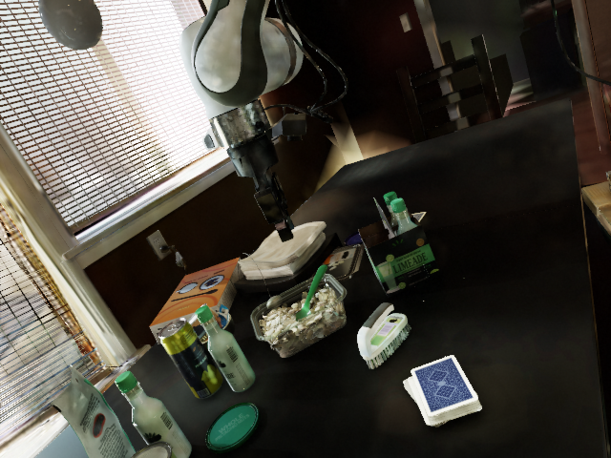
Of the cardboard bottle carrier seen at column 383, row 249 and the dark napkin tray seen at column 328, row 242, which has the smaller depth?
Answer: the cardboard bottle carrier
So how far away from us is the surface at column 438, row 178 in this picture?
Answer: about 132.4 cm
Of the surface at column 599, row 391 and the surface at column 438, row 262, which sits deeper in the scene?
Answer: the surface at column 438, row 262
